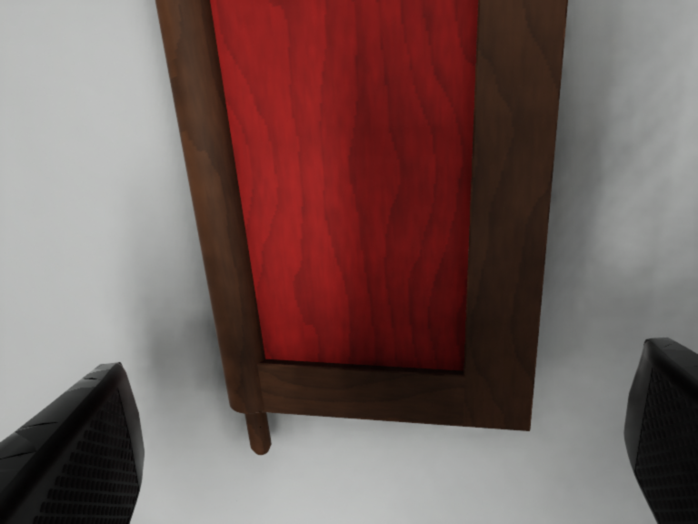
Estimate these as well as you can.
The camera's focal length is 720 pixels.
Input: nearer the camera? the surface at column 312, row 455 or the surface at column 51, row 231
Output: surface at column 51, row 231
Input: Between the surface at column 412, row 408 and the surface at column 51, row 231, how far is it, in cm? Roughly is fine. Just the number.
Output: 8
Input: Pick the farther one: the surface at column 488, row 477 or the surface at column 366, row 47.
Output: surface at column 488, row 477
